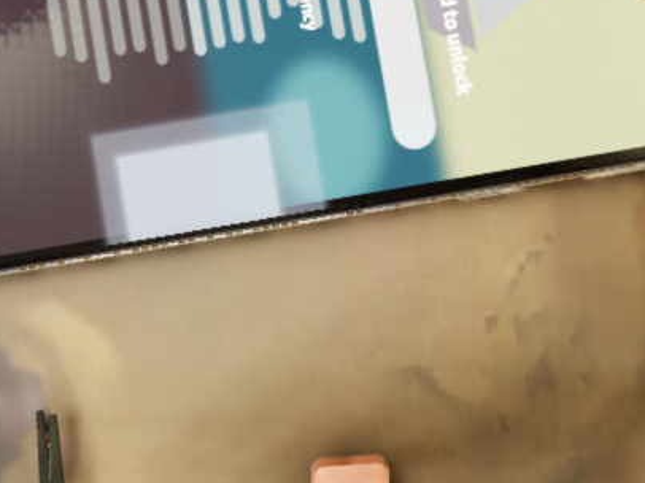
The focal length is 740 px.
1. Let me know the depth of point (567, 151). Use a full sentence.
The camera's distance to point (567, 151) comes out to 4.7 inches.
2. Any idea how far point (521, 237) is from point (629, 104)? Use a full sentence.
The vector from point (521, 237) to point (629, 104) has a length of 1.1 inches.
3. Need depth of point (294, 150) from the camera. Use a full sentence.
The camera is separated from point (294, 150) by 4.7 inches.
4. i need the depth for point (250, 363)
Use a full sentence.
The estimated depth of point (250, 363) from the camera is 5.0 inches.
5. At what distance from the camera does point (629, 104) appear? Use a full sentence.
The camera is separated from point (629, 104) by 4.7 inches.
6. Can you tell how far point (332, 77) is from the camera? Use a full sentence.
The z-distance from the camera to point (332, 77) is 4.7 inches.
